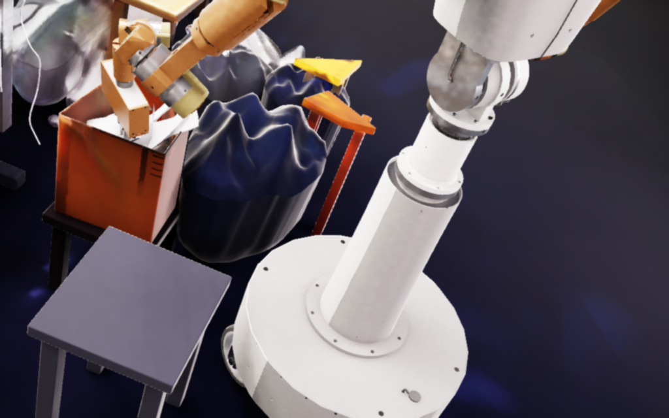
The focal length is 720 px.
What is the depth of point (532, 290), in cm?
248.5
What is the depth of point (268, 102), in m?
2.216
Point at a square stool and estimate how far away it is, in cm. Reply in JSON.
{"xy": [131, 323], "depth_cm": 134.6}
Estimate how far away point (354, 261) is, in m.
1.516
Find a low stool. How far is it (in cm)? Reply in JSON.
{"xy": [63, 223], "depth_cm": 170.3}
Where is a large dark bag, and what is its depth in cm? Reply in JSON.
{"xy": [226, 208], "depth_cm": 180.6}
